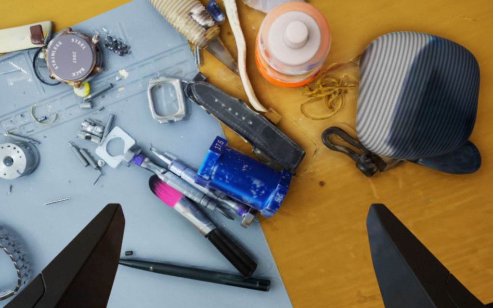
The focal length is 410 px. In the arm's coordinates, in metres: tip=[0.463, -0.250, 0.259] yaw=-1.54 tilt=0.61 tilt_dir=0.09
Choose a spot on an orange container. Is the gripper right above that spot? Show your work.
Orange container: at (295, 31)
Going straight down, the gripper lands at: (255, 159)
Offset right in the image: about 0.026 m
Offset up in the image: about 0.086 m
Image right, in the arm's axes = (cos(yaw), sin(yaw)) = (cos(-1.54), sin(-1.54)) = (0.031, -1.000)
Image up, in the arm's axes = (-sin(yaw), cos(yaw)) = (1.000, 0.031)
Move = offset right * image right + offset up * image up = 0.026 * (0.031, -1.000) + 0.086 * (1.000, 0.031) = (0.087, -0.023) m
Target = tip + move = (0.463, -0.250) + (0.087, -0.023) = (0.550, -0.273) m
Length of the move = sqrt(0.087^2 + (-0.023)^2) = 0.090 m
Lined up (within 0.02 m)? 0.090 >= 0.02, so no
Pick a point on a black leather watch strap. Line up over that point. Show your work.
Black leather watch strap: at (290, 159)
Going straight down, the gripper lands at: (255, 159)
Offset right in the image: about 0.029 m
Offset up in the image: about -0.001 m
Image right, in the arm's axes = (cos(yaw), sin(yaw)) = (cos(-1.54), sin(-1.54)) = (0.031, -1.000)
Image up, in the arm's axes = (-sin(yaw), cos(yaw)) = (1.000, 0.031)
Move = offset right * image right + offset up * image up = 0.029 * (0.031, -1.000) + (-0.001) * (1.000, 0.031) = (0.000, -0.029) m
Target = tip + move = (0.463, -0.250) + (0.000, -0.029) = (0.463, -0.279) m
Length of the move = sqrt(0.000^2 + (-0.029)^2) = 0.029 m
Lined up already (within 0.02 m)? 0.029 >= 0.02, so no
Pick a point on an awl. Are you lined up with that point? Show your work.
Awl: at (196, 16)
Going straight down, the gripper lands at: (255, 159)
Offset right in the image: about -0.047 m
Offset up in the image: about 0.116 m
Image right, in the arm's axes = (cos(yaw), sin(yaw)) = (cos(-1.54), sin(-1.54)) = (0.031, -1.000)
Image up, in the arm's axes = (-sin(yaw), cos(yaw)) = (1.000, 0.031)
Move = offset right * image right + offset up * image up = -0.047 * (0.031, -1.000) + 0.116 * (1.000, 0.031) = (0.115, 0.051) m
Target = tip + move = (0.463, -0.250) + (0.115, 0.051) = (0.578, -0.199) m
Length of the move = sqrt(0.115^2 + 0.051^2) = 0.126 m
Lined up (within 0.02 m)? 0.126 >= 0.02, so no
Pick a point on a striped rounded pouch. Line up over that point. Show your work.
Striped rounded pouch: at (422, 120)
Going straight down, the gripper lands at: (255, 159)
Offset right in the image: about 0.127 m
Offset up in the image: about 0.032 m
Image right, in the arm's axes = (cos(yaw), sin(yaw)) = (cos(-1.54), sin(-1.54)) = (0.031, -1.000)
Image up, in the arm's axes = (-sin(yaw), cos(yaw)) = (1.000, 0.031)
Move = offset right * image right + offset up * image up = 0.127 * (0.031, -1.000) + 0.032 * (1.000, 0.031) = (0.036, -0.126) m
Target = tip + move = (0.463, -0.250) + (0.036, -0.126) = (0.499, -0.376) m
Length of the move = sqrt(0.036^2 + (-0.126)^2) = 0.131 m
Lined up already (within 0.02 m)? 0.131 >= 0.02, so no
